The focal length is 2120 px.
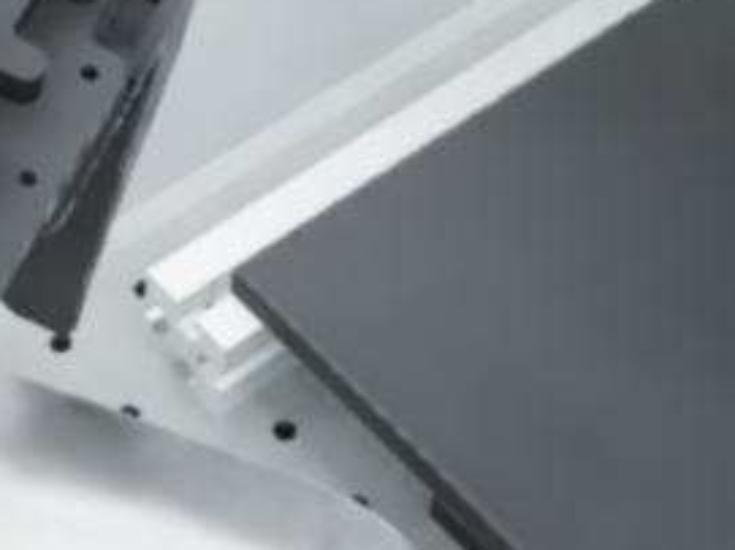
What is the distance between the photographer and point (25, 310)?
0.37 meters

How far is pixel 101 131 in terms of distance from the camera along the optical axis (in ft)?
0.99

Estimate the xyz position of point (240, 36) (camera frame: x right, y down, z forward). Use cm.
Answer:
(-3.5, -6.5, 57.6)

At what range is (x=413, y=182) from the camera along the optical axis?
487 millimetres

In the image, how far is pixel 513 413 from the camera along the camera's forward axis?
1.486ft

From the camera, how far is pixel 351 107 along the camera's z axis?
0.56 m

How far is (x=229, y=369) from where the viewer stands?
0.47 metres

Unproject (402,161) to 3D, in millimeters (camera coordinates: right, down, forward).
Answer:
(8, -26, 492)

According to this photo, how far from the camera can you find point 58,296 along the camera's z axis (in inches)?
14.44

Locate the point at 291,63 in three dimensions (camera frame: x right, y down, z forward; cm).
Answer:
(-2.0, -5.7, 57.2)

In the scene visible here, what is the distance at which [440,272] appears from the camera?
0.47m

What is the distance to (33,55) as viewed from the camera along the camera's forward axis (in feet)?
0.92
